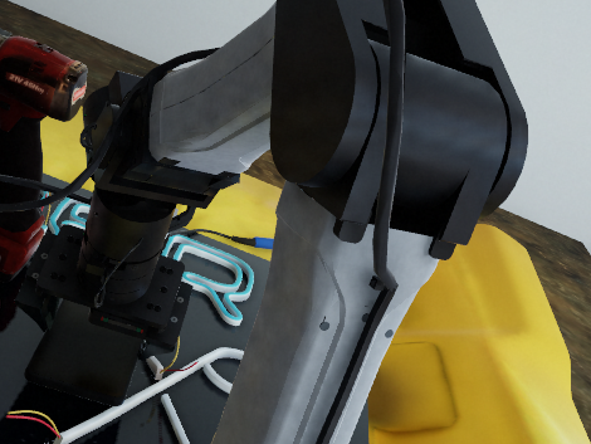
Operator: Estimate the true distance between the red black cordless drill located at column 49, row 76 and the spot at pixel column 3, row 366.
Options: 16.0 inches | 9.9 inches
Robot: 9.9 inches
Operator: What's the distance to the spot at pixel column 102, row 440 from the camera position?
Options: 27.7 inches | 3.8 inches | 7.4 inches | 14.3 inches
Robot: 27.7 inches
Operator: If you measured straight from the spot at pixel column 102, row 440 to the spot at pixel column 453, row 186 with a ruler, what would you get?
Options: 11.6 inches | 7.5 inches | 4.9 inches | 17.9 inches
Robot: 17.9 inches
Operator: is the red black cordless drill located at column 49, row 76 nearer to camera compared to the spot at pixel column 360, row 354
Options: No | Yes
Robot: No
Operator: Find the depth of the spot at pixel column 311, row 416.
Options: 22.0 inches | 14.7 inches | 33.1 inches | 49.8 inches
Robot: 14.7 inches
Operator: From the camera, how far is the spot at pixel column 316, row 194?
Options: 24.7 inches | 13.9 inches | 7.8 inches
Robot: 13.9 inches
